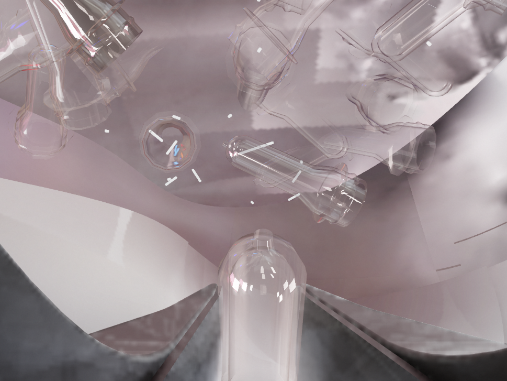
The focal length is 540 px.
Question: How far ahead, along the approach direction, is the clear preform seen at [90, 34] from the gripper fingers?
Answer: ~11.3 cm

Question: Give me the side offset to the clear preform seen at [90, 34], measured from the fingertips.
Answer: left: 5.8 cm

